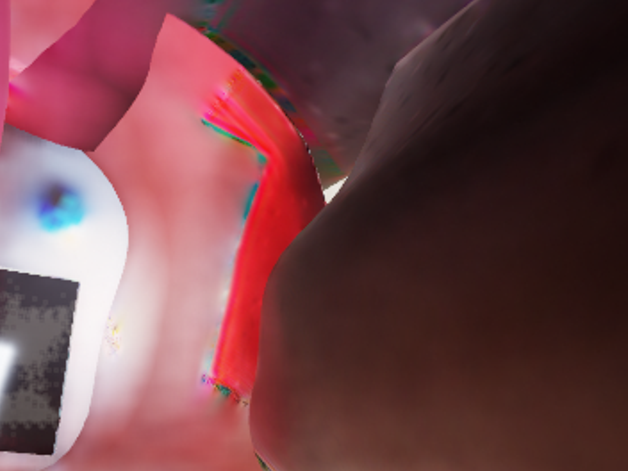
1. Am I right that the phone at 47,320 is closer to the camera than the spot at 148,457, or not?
Nope
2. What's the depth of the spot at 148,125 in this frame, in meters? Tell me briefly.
Measured from the camera, the spot at 148,125 is 0.450 m away.
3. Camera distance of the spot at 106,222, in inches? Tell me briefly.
The range from the camera to the spot at 106,222 is 20.6 in.
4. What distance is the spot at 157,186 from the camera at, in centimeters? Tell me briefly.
The z-distance from the camera to the spot at 157,186 is 48.6 cm.
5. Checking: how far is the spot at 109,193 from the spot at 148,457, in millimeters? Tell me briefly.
The distance from the spot at 109,193 to the spot at 148,457 is 224 mm.
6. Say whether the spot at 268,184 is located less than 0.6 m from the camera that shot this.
Yep
